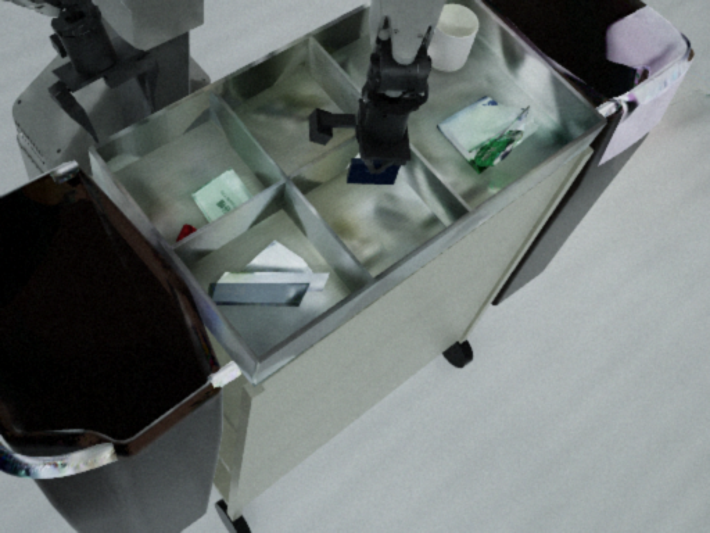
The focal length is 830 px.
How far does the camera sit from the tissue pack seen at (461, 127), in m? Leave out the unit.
1.46

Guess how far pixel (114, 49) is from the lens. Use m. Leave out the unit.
1.07

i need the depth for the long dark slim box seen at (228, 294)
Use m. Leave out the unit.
1.24

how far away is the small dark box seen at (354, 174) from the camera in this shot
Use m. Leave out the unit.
1.24

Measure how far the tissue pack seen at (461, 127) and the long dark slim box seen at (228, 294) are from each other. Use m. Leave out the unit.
0.52

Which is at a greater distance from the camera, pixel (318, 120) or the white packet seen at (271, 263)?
white packet seen at (271, 263)

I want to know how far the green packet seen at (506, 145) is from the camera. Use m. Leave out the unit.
1.40

